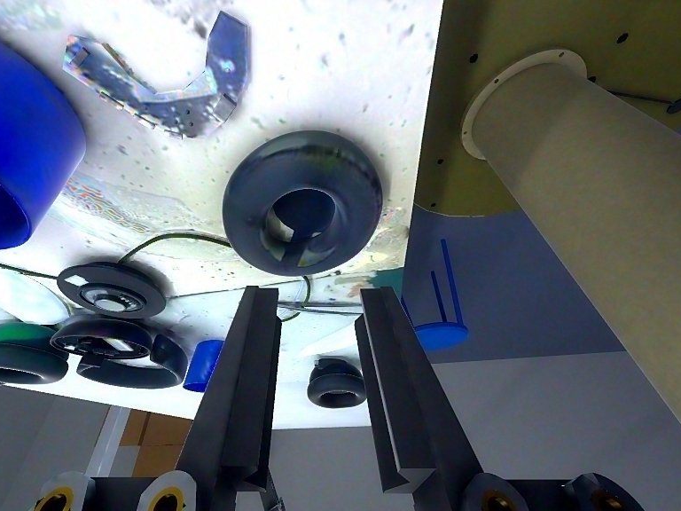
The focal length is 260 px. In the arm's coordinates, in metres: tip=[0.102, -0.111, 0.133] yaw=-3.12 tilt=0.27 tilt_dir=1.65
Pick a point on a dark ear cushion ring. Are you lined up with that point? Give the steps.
Dark ear cushion ring: pixel (330, 200)
Where the gripper would land: (313, 196)
Error right in the image ~ 0.009 m
Error up in the image ~ -0.003 m
Image right, in the arm's axes = (cos(yaw), sin(yaw)) = (cos(-3.12), sin(-3.12)) = (-1.000, -0.022)
Image up, in the arm's axes = (-sin(yaw), cos(yaw)) = (0.022, -1.000)
Move = error right * image right + error up * image up = 0.009 * (-1.000, -0.022) + (-0.003) * (0.022, -1.000) = (-0.009, 0.003) m
Target = tip + move = (0.102, -0.111) + (-0.009, 0.003) = (0.093, -0.108) m
Distance to move = sqrt((-0.009)**2 + 0.003**2) = 0.009 m
Lined up (within 0.02 m)? 0.009 < 0.02, so yes
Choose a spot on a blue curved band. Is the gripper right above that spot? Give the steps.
Blue curved band: pixel (227, 49)
Where the gripper would land: (313, 196)
Error right in the image ~ -0.031 m
Error up in the image ~ 0.067 m
Image right, in the arm's axes = (cos(yaw), sin(yaw)) = (cos(-3.12), sin(-3.12)) = (-1.000, -0.022)
Image up, in the arm's axes = (-sin(yaw), cos(yaw)) = (0.022, -1.000)
Move = error right * image right + error up * image up = -0.031 * (-1.000, -0.022) + 0.067 * (0.022, -1.000) = (0.032, -0.066) m
Target = tip + move = (0.102, -0.111) + (0.032, -0.066) = (0.134, -0.177) m
Distance to move = sqrt(0.032**2 + (-0.066)**2) = 0.073 m
Lined up (within 0.02 m)? 0.073 >= 0.02, so no
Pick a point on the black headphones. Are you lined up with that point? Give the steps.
Black headphones: pixel (98, 336)
Where the gripper would land: (313, 196)
Error right in the image ~ -0.197 m
Error up in the image ~ -0.142 m
Image right, in the arm's axes = (cos(yaw), sin(yaw)) = (cos(-3.12), sin(-3.12)) = (-1.000, -0.022)
Image up, in the arm's axes = (-sin(yaw), cos(yaw)) = (0.022, -1.000)
Move = error right * image right + error up * image up = -0.197 * (-1.000, -0.022) + (-0.142) * (0.022, -1.000) = (0.194, 0.146) m
Target = tip + move = (0.102, -0.111) + (0.194, 0.146) = (0.296, 0.035) m
Distance to move = sqrt(0.194**2 + 0.146**2) = 0.243 m
Lined up (within 0.02 m)? 0.243 >= 0.02, so no
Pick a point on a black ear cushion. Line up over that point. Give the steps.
Black ear cushion: pixel (338, 376)
Where the gripper would land: (313, 196)
Error right in the image ~ 0.038 m
Error up in the image ~ -0.293 m
Image right, in the arm's axes = (cos(yaw), sin(yaw)) = (cos(-3.12), sin(-3.12)) = (-1.000, -0.022)
Image up, in the arm's axes = (-sin(yaw), cos(yaw)) = (0.022, -1.000)
Move = error right * image right + error up * image up = 0.038 * (-1.000, -0.022) + (-0.293) * (0.022, -1.000) = (-0.044, 0.292) m
Target = tip + move = (0.102, -0.111) + (-0.044, 0.292) = (0.058, 0.181) m
Distance to move = sqrt((-0.044)**2 + 0.292**2) = 0.295 m
Already lined up (within 0.02 m)? 0.295 >= 0.02, so no
